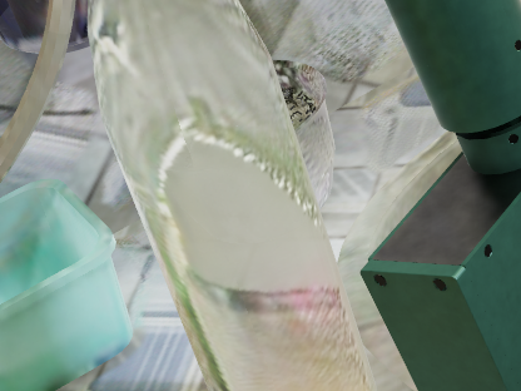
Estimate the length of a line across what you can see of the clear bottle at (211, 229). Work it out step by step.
Actual size ≈ 7.4 cm
Edges: (153, 248), (315, 196)
Size in the image = √((315 - 153)² + (248 - 196)²) = 170 px
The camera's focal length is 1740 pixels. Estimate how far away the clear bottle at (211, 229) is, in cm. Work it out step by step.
Distance from the camera = focal length · actual size / size in the image = 1740 · 7.4 / 170 = 75.7 cm
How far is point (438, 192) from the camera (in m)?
0.630
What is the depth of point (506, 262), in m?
0.599
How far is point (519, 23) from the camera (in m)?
0.599
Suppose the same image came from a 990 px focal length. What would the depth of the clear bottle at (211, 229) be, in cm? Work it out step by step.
Distance from the camera = focal length · actual size / size in the image = 990 · 7.4 / 170 = 43.1 cm
